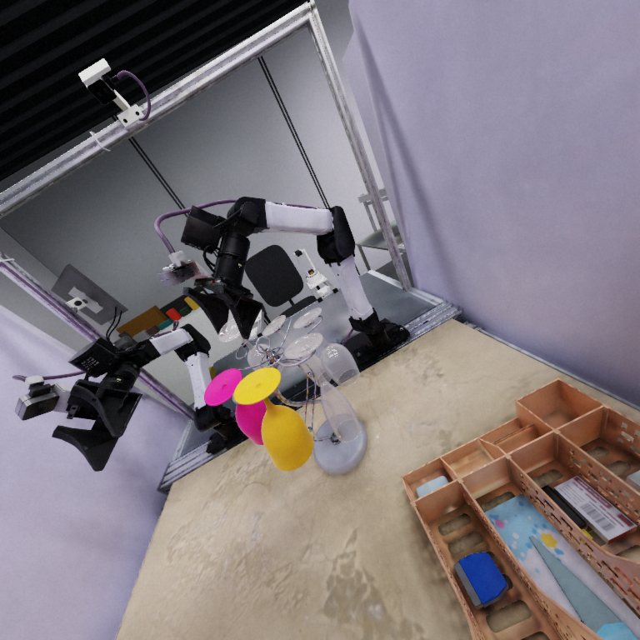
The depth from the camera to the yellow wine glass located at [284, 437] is 36.2cm.
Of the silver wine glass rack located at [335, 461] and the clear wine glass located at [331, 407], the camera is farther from the silver wine glass rack.
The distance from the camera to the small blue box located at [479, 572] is 30.7cm.
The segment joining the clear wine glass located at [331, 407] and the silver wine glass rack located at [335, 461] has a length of 22.5cm.
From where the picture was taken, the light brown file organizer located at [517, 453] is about 34.2cm away.
